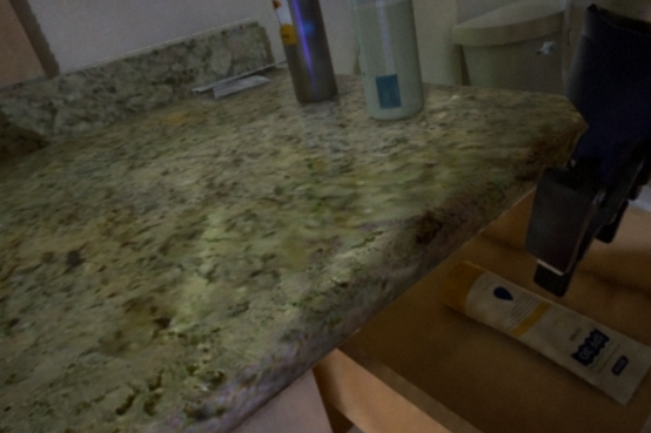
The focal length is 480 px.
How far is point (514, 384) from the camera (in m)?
0.35
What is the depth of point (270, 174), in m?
0.41
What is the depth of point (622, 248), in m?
0.40
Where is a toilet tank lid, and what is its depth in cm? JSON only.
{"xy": [500, 29], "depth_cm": 98.9}
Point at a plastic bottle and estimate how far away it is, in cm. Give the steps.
Pixel: (376, 51)
Edge pixels: (356, 47), (416, 36)
Size in the image = √((416 − 356)² + (47 − 36)²) = 61 px
Actual size ≈ 5.7 cm
Depth = focal length × actual size ÷ size in the image = 480 × 5.7 ÷ 61 = 44.9 cm
